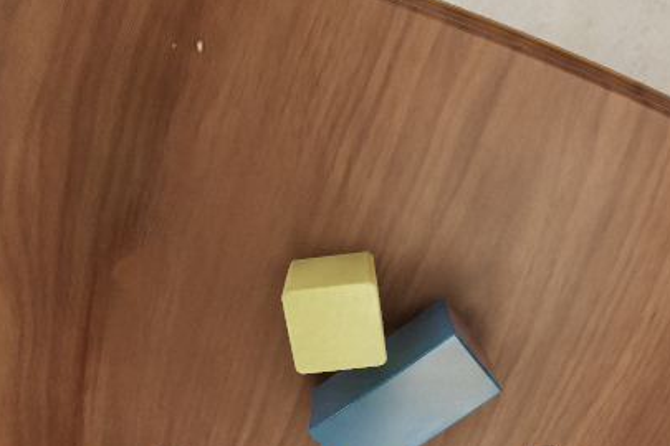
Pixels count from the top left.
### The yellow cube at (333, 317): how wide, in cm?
2.9 cm.

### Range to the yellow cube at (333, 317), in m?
0.196 m.

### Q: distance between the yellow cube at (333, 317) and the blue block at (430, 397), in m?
0.043 m.

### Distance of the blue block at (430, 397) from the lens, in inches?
8.0 in.

